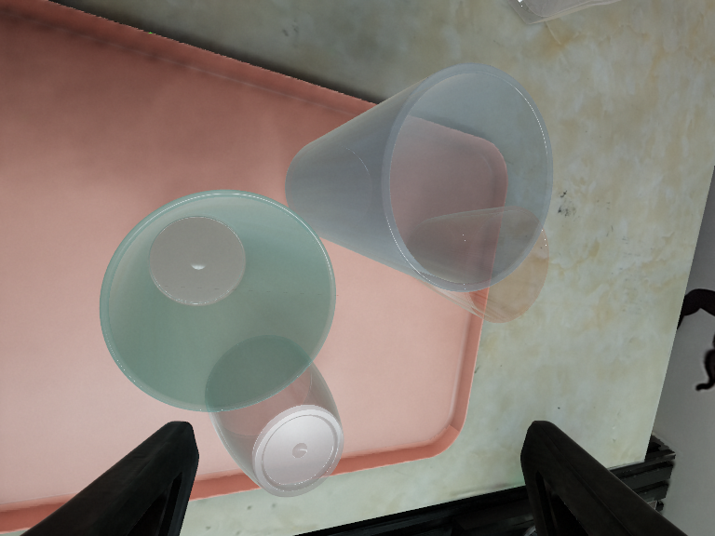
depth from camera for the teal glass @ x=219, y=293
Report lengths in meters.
0.244 meters
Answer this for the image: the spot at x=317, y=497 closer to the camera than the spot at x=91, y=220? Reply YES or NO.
NO
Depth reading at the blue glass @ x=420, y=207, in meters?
0.237 meters
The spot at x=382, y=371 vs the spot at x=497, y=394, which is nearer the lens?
the spot at x=382, y=371
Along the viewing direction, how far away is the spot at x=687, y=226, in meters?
0.496 meters
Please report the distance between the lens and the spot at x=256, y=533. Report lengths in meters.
0.293 meters
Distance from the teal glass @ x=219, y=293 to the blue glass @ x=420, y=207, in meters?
0.131 meters
